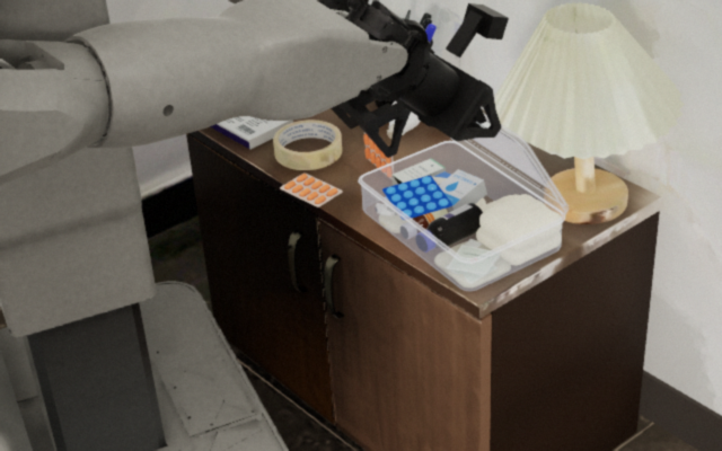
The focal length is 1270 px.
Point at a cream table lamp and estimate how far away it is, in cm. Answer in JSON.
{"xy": [570, 56], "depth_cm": 142.0}
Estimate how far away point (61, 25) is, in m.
1.133
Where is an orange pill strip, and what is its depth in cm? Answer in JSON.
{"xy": [305, 184], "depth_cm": 165.5}
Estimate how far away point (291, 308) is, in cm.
179.8
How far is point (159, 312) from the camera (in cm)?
169.1
